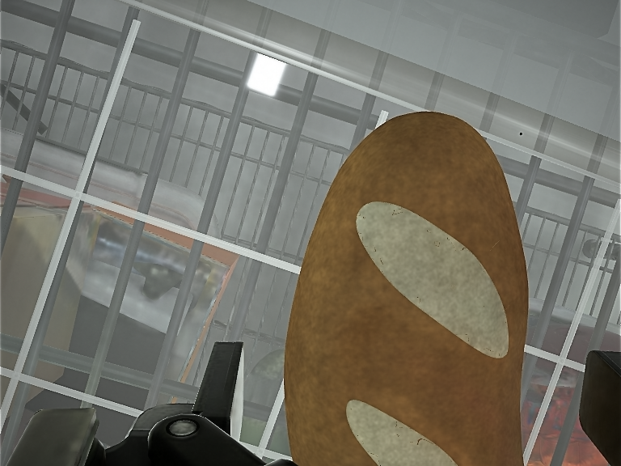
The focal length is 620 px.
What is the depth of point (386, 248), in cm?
14.6
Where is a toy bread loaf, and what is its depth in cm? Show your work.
Location: (410, 315)
Edges: (295, 287), (530, 287)
Size in pixels = 530 − 295 = 235 px
Physical size ≈ 6.0 cm
Depth = focal length × physical size / size in pixels = 620 × 6.0 / 235 = 15.8 cm
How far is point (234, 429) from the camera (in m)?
0.126
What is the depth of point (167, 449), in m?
0.102
